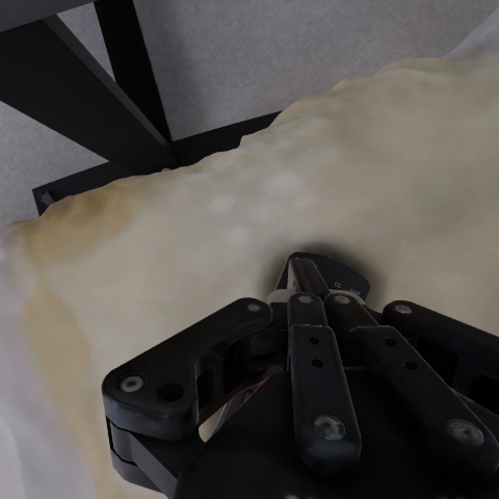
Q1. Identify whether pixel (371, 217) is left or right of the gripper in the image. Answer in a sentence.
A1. Pixel (371, 217) is positioned to the gripper's right.

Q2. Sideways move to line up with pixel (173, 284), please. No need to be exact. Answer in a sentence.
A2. Seen from the wrist camera, pixel (173, 284) is offset from the fingertips by 7 cm left.

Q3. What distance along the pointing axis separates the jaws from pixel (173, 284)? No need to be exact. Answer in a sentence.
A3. Counting only the direction the gripper points, pixel (173, 284) is ahead of the jaw tips by 3 cm.

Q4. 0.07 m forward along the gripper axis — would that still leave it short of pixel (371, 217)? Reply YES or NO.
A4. NO.

